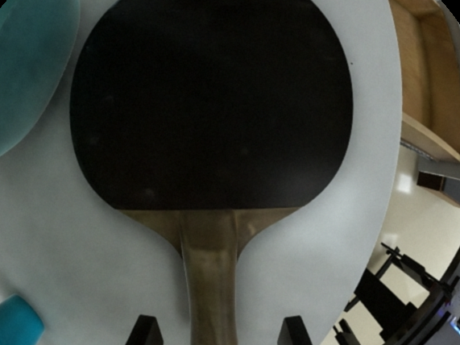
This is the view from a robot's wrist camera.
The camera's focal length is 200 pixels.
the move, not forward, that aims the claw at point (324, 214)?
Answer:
2.4 in right, 1.6 in up
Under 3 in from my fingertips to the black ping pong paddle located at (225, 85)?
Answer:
No
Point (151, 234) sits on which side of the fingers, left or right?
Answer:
Left
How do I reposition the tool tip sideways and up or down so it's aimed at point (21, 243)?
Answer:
7.3 in left, 0.2 in up
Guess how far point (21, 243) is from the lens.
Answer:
Approximately 4.3 in
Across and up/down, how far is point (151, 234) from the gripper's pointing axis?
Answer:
1.5 in left, 1.1 in up
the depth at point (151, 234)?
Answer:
Approximately 4.2 in
